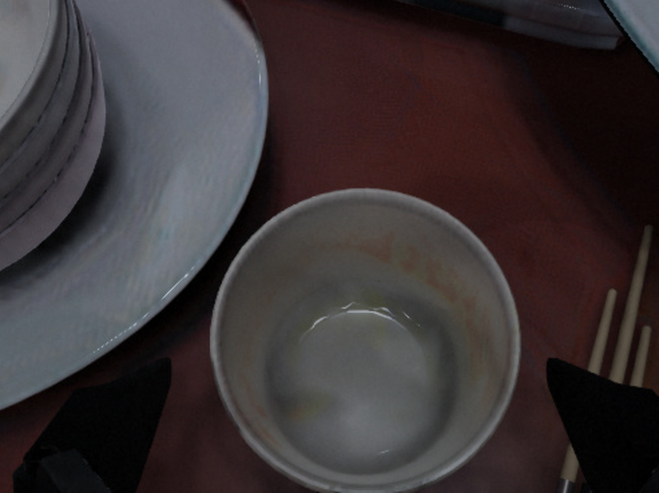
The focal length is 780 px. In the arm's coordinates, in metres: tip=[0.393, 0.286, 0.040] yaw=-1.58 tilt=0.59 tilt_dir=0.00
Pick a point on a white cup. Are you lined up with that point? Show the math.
White cup: at (403, 384)
Going straight down, the gripper lands at: (355, 381)
Error right in the picture ~ 0.014 m
Error up in the picture ~ -0.001 m
Picture right, in the arm's axes = (cos(yaw), sin(yaw)) = (cos(-1.58), sin(-1.58)) = (-0.009, -1.000)
Picture up, in the arm's axes = (-sin(yaw), cos(yaw)) = (1.000, -0.009)
Move = error right * picture right + error up * picture up = 0.014 * (-0.009, -1.000) + (-0.001) * (1.000, -0.009) = (-0.001, -0.014) m
Goal = tip + move = (0.393, 0.286) + (-0.001, -0.014) = (0.392, 0.272) m
Distance to move = sqrt((-0.001)**2 + (-0.014)**2) = 0.014 m
Lined up (within 0.02 m)? 0.014 < 0.02, so yes
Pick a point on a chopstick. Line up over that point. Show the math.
Chopstick: at (642, 354)
Going straight down, the gripper lands at: (355, 381)
Error right in the picture ~ 0.089 m
Error up in the picture ~ 0.009 m
Picture right, in the arm's axes = (cos(yaw), sin(yaw)) = (cos(-1.58), sin(-1.58)) = (-0.009, -1.000)
Picture up, in the arm's axes = (-sin(yaw), cos(yaw)) = (1.000, -0.009)
Move = error right * picture right + error up * picture up = 0.089 * (-0.009, -1.000) + 0.009 * (1.000, -0.009) = (0.008, -0.089) m
Goal = tip + move = (0.393, 0.286) + (0.008, -0.089) = (0.401, 0.197) m
Distance to move = sqrt(0.008**2 + (-0.089)**2) = 0.089 m
Lined up already (within 0.02 m)? 0.089 >= 0.02, so no
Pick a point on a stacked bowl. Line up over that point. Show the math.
Stacked bowl: at (80, 95)
Going straight down, the gripper lands at: (355, 381)
Error right in the picture ~ -0.074 m
Error up in the picture ~ 0.064 m
Picture right, in the arm's axes = (cos(yaw), sin(yaw)) = (cos(-1.58), sin(-1.58)) = (-0.009, -1.000)
Picture up, in the arm's axes = (-sin(yaw), cos(yaw)) = (1.000, -0.009)
Move = error right * picture right + error up * picture up = -0.074 * (-0.009, -1.000) + 0.064 * (1.000, -0.009) = (0.065, 0.073) m
Goal = tip + move = (0.393, 0.286) + (0.065, 0.073) = (0.458, 0.359) m
Distance to move = sqrt(0.065**2 + 0.073**2) = 0.098 m
Lined up already (within 0.02 m)? 0.098 >= 0.02, so no
